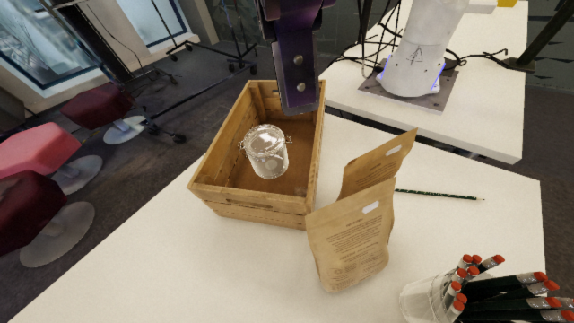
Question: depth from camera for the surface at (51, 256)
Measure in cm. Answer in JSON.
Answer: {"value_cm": 117.3}

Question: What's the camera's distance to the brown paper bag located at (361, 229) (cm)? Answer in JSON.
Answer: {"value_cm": 24.3}

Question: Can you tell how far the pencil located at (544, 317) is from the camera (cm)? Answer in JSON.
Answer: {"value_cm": 15.6}

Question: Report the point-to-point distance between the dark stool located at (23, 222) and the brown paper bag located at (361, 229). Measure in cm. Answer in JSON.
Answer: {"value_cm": 169.7}

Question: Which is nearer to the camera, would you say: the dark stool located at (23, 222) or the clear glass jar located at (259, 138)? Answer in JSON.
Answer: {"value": "clear glass jar"}

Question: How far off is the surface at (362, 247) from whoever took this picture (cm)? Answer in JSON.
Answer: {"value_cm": 25.3}

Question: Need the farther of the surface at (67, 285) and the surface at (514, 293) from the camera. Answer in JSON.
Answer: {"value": "surface at (67, 285)"}

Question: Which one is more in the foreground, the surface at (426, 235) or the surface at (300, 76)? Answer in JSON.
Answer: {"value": "surface at (300, 76)"}

